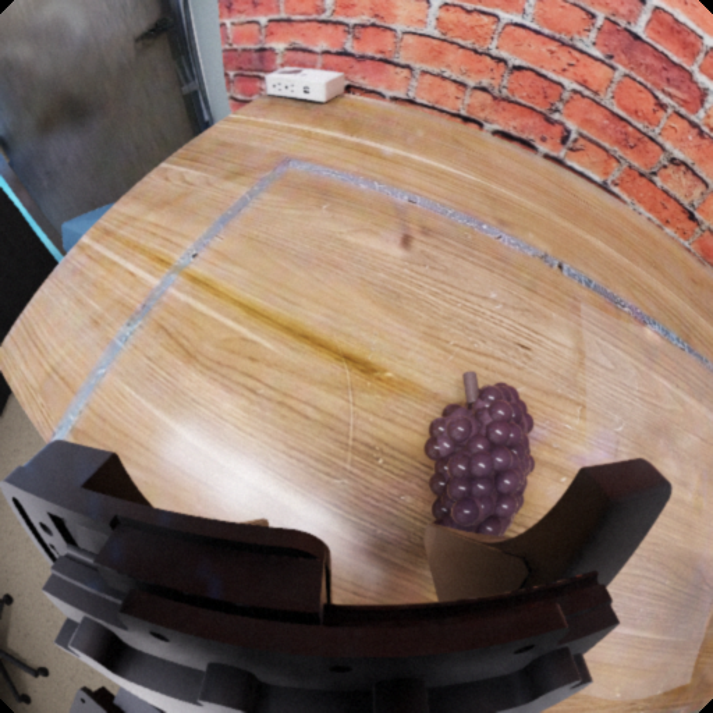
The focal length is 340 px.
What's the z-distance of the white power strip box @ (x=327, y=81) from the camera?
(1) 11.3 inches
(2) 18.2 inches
(2)
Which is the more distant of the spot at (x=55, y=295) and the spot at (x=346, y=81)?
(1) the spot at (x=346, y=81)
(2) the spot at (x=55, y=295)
(1)
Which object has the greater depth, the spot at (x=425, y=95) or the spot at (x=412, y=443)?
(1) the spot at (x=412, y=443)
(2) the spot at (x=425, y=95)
(2)
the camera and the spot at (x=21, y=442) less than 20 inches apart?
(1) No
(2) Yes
(1)
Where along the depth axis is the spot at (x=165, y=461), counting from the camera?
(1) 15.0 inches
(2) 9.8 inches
(2)
